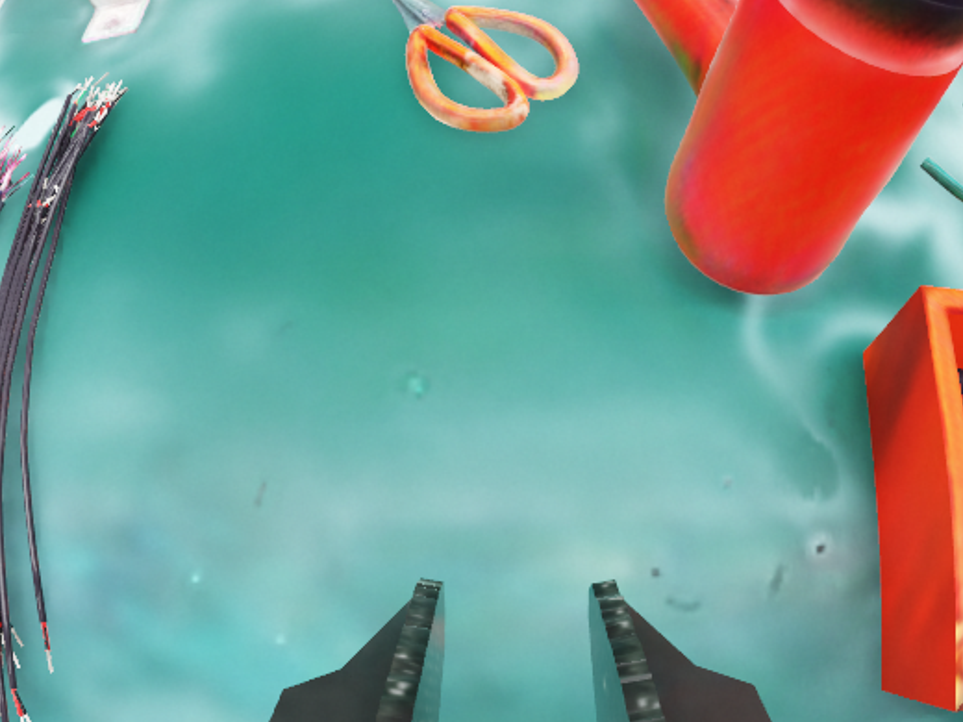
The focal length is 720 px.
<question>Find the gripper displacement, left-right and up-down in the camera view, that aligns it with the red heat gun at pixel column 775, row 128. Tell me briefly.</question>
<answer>Approximately 0.073 m to the right and 0.083 m up.</answer>
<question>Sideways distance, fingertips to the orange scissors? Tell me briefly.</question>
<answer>For the orange scissors: 0.007 m to the left.</answer>
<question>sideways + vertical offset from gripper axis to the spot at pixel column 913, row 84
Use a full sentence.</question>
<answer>The move is 0.099 m to the right and 0.094 m up.</answer>
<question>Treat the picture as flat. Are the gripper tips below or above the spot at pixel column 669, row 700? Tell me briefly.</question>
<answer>The gripper tips appear above the spot at pixel column 669, row 700 in the picture.</answer>
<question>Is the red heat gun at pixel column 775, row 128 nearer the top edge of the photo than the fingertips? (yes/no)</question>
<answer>Yes.</answer>
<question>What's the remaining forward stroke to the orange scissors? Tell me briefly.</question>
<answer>About 0.218 m along the axis.</answer>
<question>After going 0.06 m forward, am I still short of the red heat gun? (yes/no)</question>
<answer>Yes.</answer>
